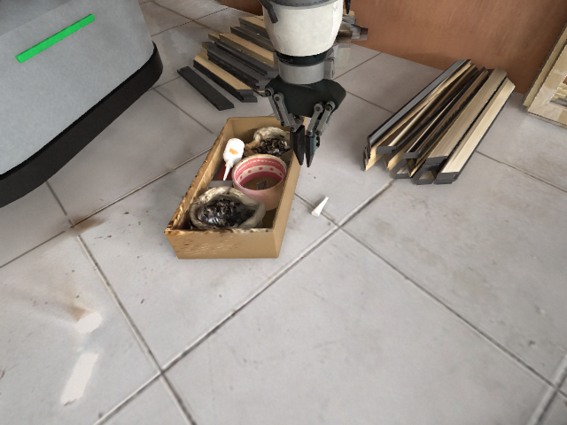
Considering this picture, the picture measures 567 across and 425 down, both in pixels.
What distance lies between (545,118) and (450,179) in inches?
11.46

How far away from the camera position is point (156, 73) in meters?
0.727

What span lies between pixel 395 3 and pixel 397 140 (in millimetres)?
435

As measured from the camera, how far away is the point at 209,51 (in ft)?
2.737

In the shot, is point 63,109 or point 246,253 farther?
point 63,109

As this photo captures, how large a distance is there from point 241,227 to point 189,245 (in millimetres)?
76

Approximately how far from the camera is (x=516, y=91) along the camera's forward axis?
0.695 m

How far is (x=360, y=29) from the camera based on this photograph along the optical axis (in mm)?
801

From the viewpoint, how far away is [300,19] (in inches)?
11.36

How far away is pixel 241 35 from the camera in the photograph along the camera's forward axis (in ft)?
2.893

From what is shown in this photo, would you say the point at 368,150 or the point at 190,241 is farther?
the point at 368,150

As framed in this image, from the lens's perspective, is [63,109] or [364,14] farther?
[364,14]

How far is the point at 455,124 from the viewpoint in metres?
0.552

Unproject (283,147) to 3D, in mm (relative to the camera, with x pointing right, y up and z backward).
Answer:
(1, 115, -583)

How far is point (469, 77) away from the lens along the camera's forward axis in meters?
0.658

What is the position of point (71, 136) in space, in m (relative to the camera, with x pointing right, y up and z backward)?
(-0.362, 0.129, -0.564)

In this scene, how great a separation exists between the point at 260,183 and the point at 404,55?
542 mm
